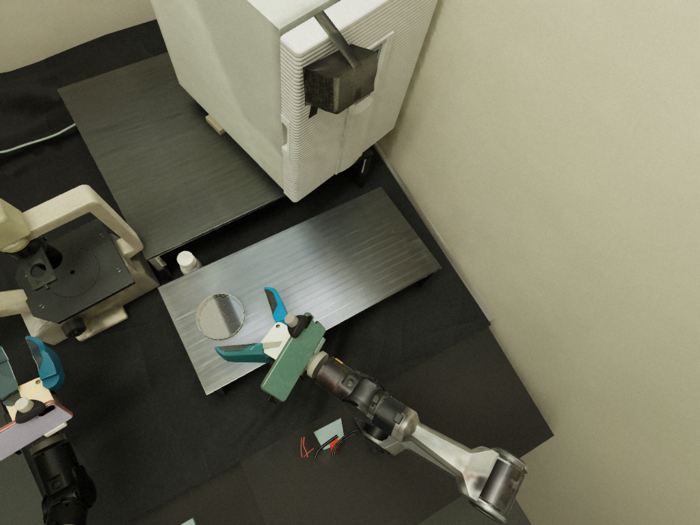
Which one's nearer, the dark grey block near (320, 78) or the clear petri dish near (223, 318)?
the dark grey block

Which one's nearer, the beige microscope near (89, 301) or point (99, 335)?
the beige microscope near (89, 301)

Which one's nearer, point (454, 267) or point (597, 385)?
point (597, 385)

